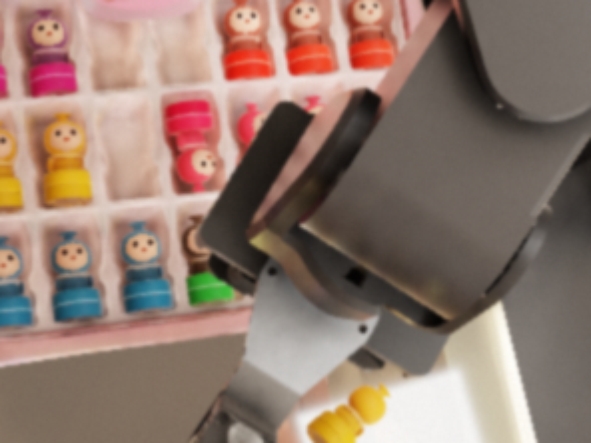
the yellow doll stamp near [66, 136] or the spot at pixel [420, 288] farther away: The yellow doll stamp near [66, 136].
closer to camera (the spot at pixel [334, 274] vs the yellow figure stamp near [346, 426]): The spot at pixel [334, 274].
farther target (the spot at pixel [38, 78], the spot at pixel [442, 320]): The spot at pixel [38, 78].
